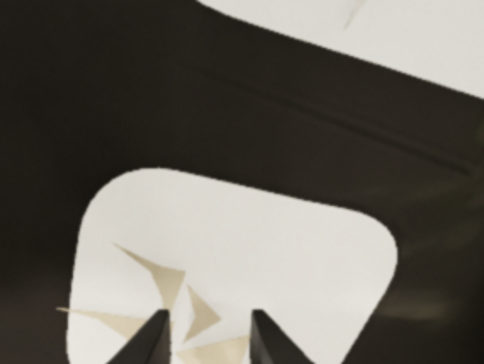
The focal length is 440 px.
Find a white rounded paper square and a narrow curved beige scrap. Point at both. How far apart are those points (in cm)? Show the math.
White rounded paper square: pixel (223, 244), depth ≈ 11.8 cm
Narrow curved beige scrap: pixel (162, 276), depth ≈ 12.0 cm
Offset in the image plane ≈ 1.9 cm
Depth offset = 12.0 − 11.8 = 0.2 cm
Straight-line distance = √(offset in the image plane² + depth offset²) = √(1.9² + 0.2²) = 1.9 cm
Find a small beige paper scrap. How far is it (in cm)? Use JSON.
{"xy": [199, 324], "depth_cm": 12.8}
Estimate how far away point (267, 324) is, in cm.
10.0
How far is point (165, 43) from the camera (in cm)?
9.5
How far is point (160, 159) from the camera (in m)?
0.108
